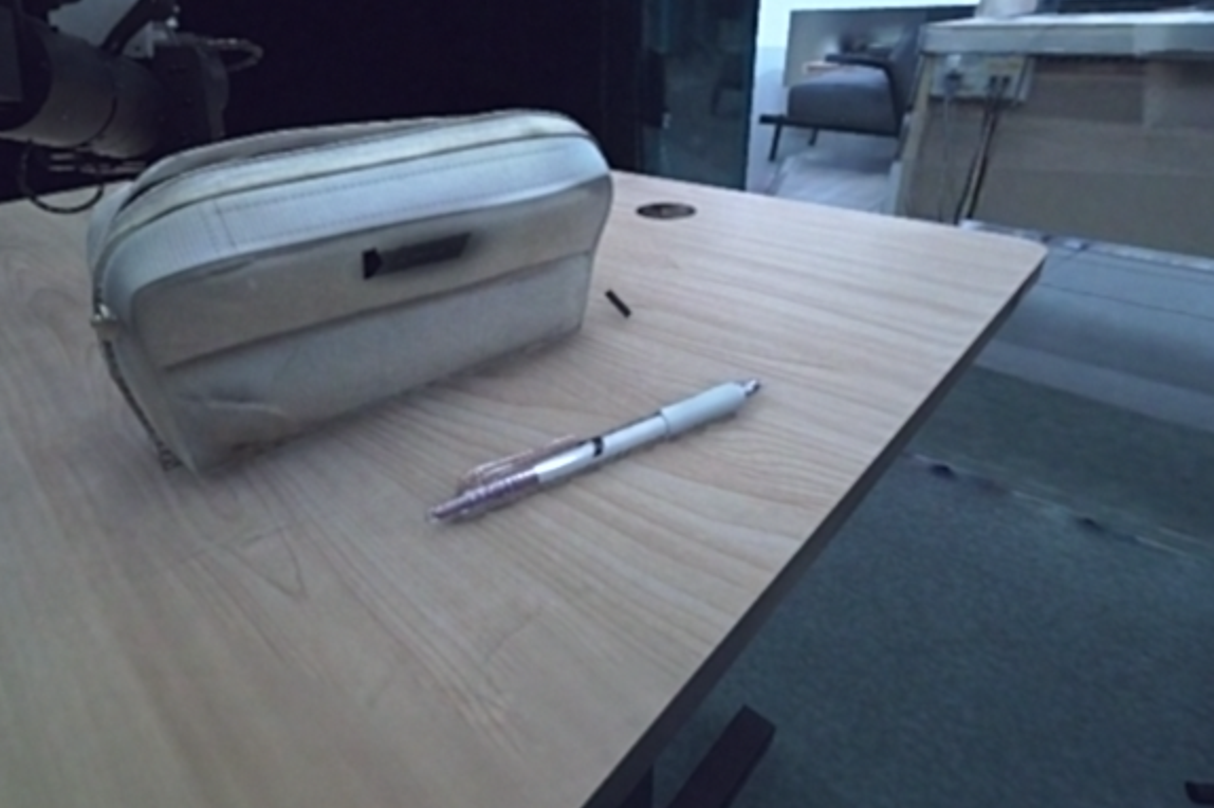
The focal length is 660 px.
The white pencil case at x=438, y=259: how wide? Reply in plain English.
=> Around 12.6 centimeters, I'd say.
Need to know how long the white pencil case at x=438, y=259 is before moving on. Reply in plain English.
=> Approximately 19.5 centimeters.
